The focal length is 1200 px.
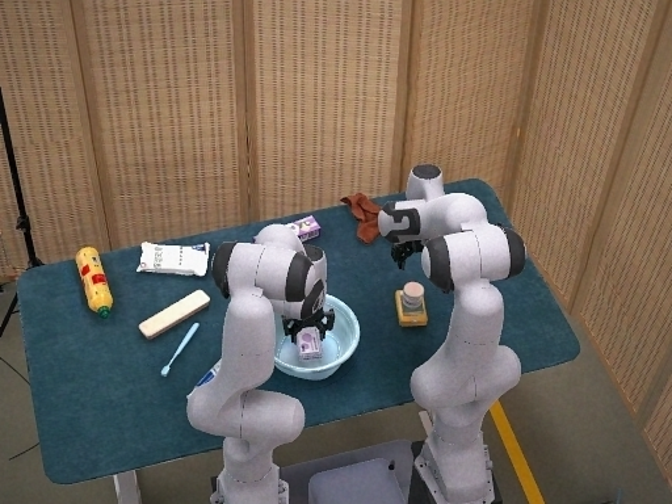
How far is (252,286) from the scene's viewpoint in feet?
8.093

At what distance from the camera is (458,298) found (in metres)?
2.480

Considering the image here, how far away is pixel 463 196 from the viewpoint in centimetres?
254.3

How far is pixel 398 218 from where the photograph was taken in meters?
2.753

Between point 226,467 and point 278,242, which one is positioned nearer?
point 278,242

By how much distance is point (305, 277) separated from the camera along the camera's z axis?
8.070ft

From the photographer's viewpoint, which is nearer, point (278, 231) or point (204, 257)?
point (278, 231)

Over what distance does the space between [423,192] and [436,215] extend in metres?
0.294

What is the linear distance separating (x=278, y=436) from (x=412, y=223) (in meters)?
0.556

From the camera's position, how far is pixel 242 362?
2.470m

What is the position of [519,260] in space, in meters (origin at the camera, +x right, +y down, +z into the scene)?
(0.377, 0.018, 2.469)

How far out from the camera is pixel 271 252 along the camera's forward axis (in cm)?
247.8

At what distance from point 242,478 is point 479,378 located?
22.81 inches

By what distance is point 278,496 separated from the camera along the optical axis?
2837 millimetres

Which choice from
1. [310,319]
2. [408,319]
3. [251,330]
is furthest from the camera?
[408,319]

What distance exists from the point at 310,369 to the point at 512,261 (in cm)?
74.1

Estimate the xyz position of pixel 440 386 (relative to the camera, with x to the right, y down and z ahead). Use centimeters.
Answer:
(22.7, 29.3, 261.1)
